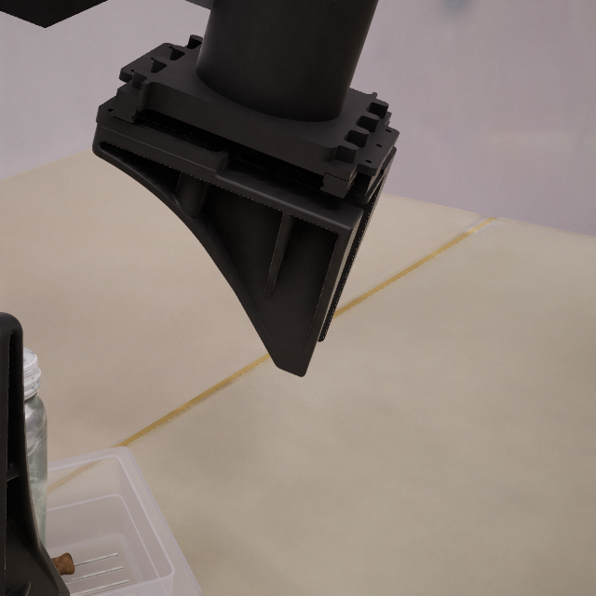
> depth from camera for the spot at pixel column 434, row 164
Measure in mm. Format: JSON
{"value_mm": 1690}
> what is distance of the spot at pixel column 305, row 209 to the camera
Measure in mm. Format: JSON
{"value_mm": 414}
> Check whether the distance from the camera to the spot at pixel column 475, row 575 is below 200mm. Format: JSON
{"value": false}
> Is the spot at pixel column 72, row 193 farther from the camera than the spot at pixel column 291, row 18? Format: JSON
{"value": true}
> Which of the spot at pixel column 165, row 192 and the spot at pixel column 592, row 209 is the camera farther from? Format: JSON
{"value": "spot at pixel column 592, row 209"}
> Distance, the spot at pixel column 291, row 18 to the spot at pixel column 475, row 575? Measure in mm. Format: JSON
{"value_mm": 257}
